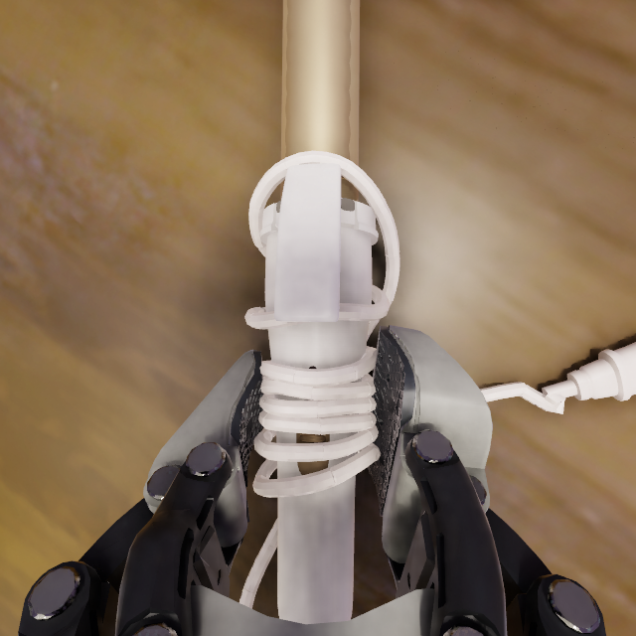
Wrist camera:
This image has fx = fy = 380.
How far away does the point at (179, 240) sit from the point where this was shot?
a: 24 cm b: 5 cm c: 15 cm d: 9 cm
c
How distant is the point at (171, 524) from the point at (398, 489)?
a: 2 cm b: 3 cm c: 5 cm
c
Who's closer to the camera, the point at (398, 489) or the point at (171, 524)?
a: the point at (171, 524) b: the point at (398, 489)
a
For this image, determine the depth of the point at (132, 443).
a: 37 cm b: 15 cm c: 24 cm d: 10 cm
b
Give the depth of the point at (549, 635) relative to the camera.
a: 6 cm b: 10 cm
a
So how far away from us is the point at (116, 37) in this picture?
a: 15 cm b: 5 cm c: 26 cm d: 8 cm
a
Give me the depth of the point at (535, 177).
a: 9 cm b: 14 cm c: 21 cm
b
